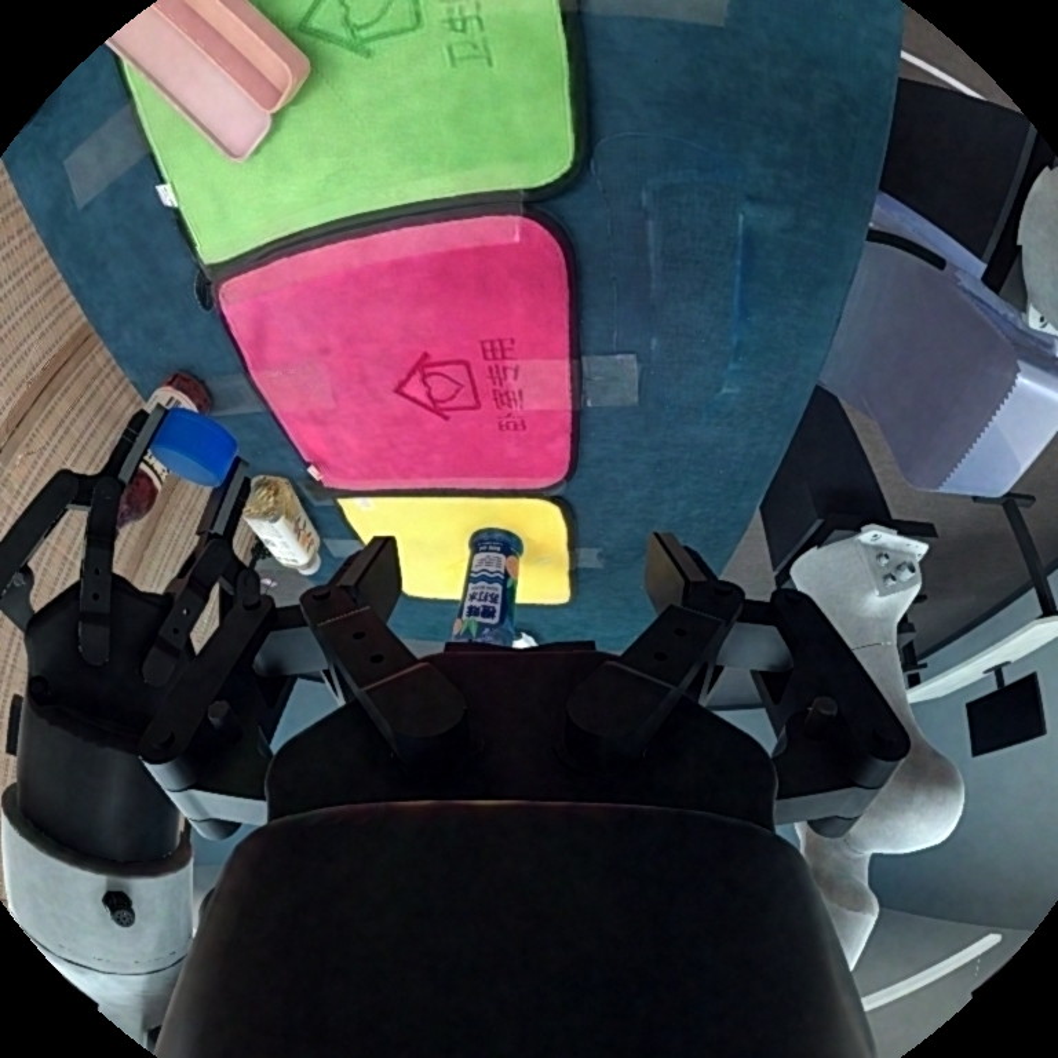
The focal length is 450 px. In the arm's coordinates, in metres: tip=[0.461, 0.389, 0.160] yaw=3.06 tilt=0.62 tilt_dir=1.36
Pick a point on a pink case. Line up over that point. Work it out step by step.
Pink case: pixel (245, 121)
Spot straight below the gripper: (551, 279)
Gap right in the image ≈ -0.190 m
Gap up in the image ≈ 0.145 m
Image right, in the arm's axes = (cos(yaw), sin(yaw)) = (cos(3.06), sin(3.06)) = (-0.997, 0.082)
Image up, in the arm's axes = (-sin(yaw), cos(yaw)) = (-0.082, -0.997)
Move = gap right × image right + gap up × image up = -0.190 × (-0.997, 0.082) + 0.145 × (-0.082, -0.997) = (0.178, -0.160) m
New position = tip + move = (0.461, 0.389) + (0.178, -0.160) = (0.639, 0.229) m
Distance to move = √(0.178² + (-0.160)²) = 0.239 m
Already lined up (within 0.02 m)? 0.239 ≥ 0.02, so no
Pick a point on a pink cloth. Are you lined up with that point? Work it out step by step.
Pink cloth: pixel (437, 378)
Spot straight below the gripper: (551, 279)
Gap right in the image ≈ -0.092 m
Gap up in the image ≈ -0.091 m
Image right, in the arm's axes = (cos(yaw), sin(yaw)) = (cos(3.06), sin(3.06)) = (-0.997, 0.082)
Image up, in the arm's axes = (-sin(yaw), cos(yaw)) = (-0.082, -0.997)
Move = gap right × image right + gap up × image up = -0.092 × (-0.997, 0.082) + (-0.091) × (-0.082, -0.997) = (0.099, 0.083) m
New position = tip + move = (0.461, 0.389) + (0.099, 0.083) = (0.560, 0.472) m
Distance to move = √(0.099² + 0.083²) = 0.129 m
Lined up (within 0.02 m)? 0.129 ≥ 0.02, so no
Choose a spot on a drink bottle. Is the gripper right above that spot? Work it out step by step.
Drink bottle: pixel (287, 515)
Spot straight below the gripper: (551, 279)
Gap right in the image ≈ -0.309 m
Gap up in the image ≈ -0.266 m
Image right, in the arm's axes = (cos(yaw), sin(yaw)) = (cos(3.06), sin(3.06)) = (-0.997, 0.082)
Image up, in the arm's axes = (-sin(yaw), cos(yaw)) = (-0.082, -0.997)
Move = gap right × image right + gap up × image up = -0.309 × (-0.997, 0.082) + (-0.266) × (-0.082, -0.997) = (0.330, 0.240) m
New position = tip + move = (0.461, 0.389) + (0.330, 0.240) = (0.791, 0.629) m
Distance to move = √(0.330² + 0.240²) = 0.408 m
Lined up (within 0.02 m)? 0.408 ≥ 0.02, so no
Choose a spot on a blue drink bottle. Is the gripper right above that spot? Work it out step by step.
Blue drink bottle: pixel (502, 553)
Spot straight below the gripper: (551, 279)
Gap right in the image ≈ -0.046 m
Gap up in the image ≈ -0.320 m
Image right, in the arm's axes = (cos(yaw), sin(yaw)) = (cos(3.06), sin(3.06)) = (-0.997, 0.082)
Image up, in the arm's axes = (-sin(yaw), cos(yaw)) = (-0.082, -0.997)
Move = gap right × image right + gap up × image up = -0.046 × (-0.997, 0.082) + (-0.320) × (-0.082, -0.997) = (0.072, 0.315) m
New position = tip + move = (0.461, 0.389) + (0.072, 0.315) = (0.533, 0.704) m
Distance to move = √(0.072² + 0.315²) = 0.323 m
Lined up (within 0.02 m)? 0.323 ≥ 0.02, so no
